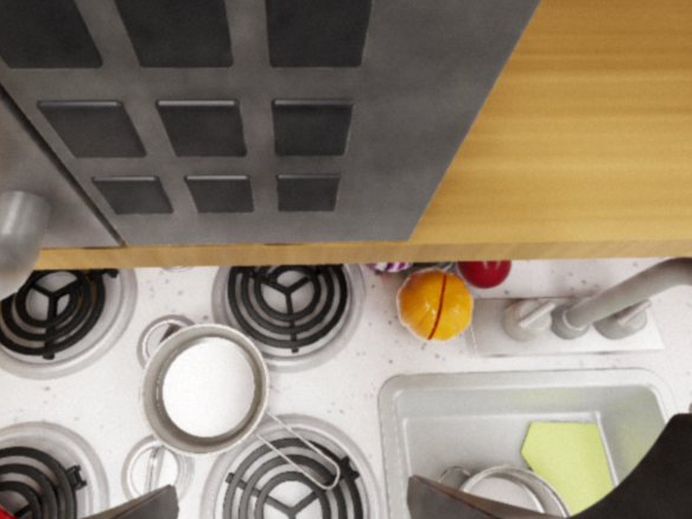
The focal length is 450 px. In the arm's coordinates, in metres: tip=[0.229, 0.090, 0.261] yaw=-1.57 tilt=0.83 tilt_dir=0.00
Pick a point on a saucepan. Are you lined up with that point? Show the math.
Saucepan: pixel (179, 400)
Spot straight below the gripper: (292, 469)
Offset right in the image ≈ -0.091 m
Offset up in the image ≈ 0.053 m
Image right, in the arm's axes = (cos(yaw), sin(yaw)) = (cos(-1.57), sin(-1.57)) = (0.001, -1.000)
Image up, in the arm's axes = (-sin(yaw), cos(yaw)) = (1.000, 0.001)
Move = offset right × image right + offset up × image up = -0.091 × (0.001, -1.000) + 0.053 × (1.000, 0.001) = (0.053, 0.091) m
Target = tip + move = (0.229, 0.090) + (0.053, 0.091) = (0.282, 0.181) m
Length of the move = √(0.053² + 0.091²) = 0.105 m
Lined up (within 0.02 m)? 0.105 ≥ 0.02, so no
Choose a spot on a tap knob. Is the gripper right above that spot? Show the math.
Tap knob: pixel (531, 322)
Spot straight below the gripper: (292, 469)
Offset right in the image ≈ 0.192 m
Offset up in the image ≈ 0.100 m
Image right, in the arm's axes = (cos(yaw), sin(yaw)) = (cos(-1.57), sin(-1.57)) = (0.001, -1.000)
Image up, in the arm's axes = (-sin(yaw), cos(yaw)) = (1.000, 0.001)
Move = offset right × image right + offset up × image up = 0.192 × (0.001, -1.000) + 0.100 × (1.000, 0.001) = (0.100, -0.192) m
Target = tip + move = (0.229, 0.090) + (0.100, -0.192) = (0.329, -0.102) m
Length of the move = √(0.100² + (-0.192)²) = 0.216 m
Lined up (within 0.02 m)? 0.216 ≥ 0.02, so no
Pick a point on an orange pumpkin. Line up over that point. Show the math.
Orange pumpkin: pixel (435, 301)
Spot straight below the gripper: (292, 469)
Offset right in the image ≈ 0.118 m
Offset up in the image ≈ 0.120 m
Image right, in the arm's axes = (cos(yaw), sin(yaw)) = (cos(-1.57), sin(-1.57)) = (0.001, -1.000)
Image up, in the arm's axes = (-sin(yaw), cos(yaw)) = (1.000, 0.001)
Move = offset right × image right + offset up × image up = 0.118 × (0.001, -1.000) + 0.120 × (1.000, 0.001) = (0.120, -0.118) m
Target = tip + move = (0.229, 0.090) + (0.120, -0.118) = (0.349, -0.028) m
Length of the move = √(0.120² + (-0.118)²) = 0.168 m
Lined up before moving (within 0.02 m)? 0.168 ≥ 0.02, so no
